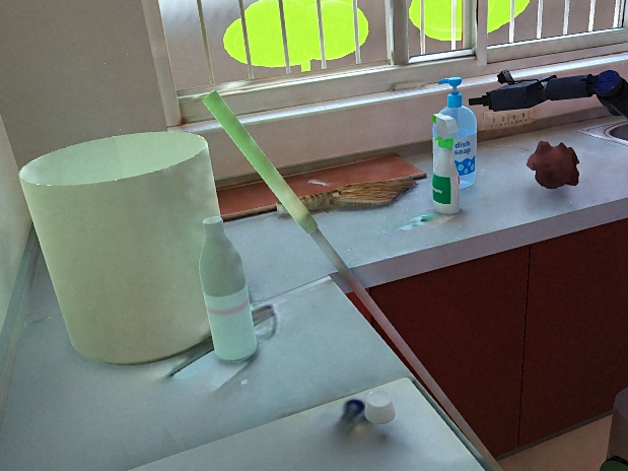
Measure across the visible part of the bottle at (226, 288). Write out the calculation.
Physical size ≈ 6.2 cm
Edge pixels: (203, 293), (246, 285)
Size in pixels = √((246 − 203)² + (293 − 285)²) = 44 px
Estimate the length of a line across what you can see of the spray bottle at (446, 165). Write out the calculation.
Physical size ≈ 22.5 cm
Edge pixels: (446, 115), (446, 215)
Size in pixels = 215 − 115 = 100 px
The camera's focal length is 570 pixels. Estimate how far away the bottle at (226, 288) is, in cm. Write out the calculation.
Distance = focal length × physical size ÷ size in pixels = 570 × 6.2 ÷ 44 = 80.3 cm
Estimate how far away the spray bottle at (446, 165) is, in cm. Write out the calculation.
Distance = focal length × physical size ÷ size in pixels = 570 × 22.5 ÷ 100 = 128.2 cm
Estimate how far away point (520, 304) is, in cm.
134.1
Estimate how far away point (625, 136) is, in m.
1.88
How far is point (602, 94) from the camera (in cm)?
113.4
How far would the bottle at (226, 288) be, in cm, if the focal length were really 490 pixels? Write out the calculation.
Distance = focal length × physical size ÷ size in pixels = 490 × 6.2 ÷ 44 = 69.0 cm
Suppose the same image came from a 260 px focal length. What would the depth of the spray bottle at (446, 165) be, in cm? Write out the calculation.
Distance = focal length × physical size ÷ size in pixels = 260 × 22.5 ÷ 100 = 58.5 cm
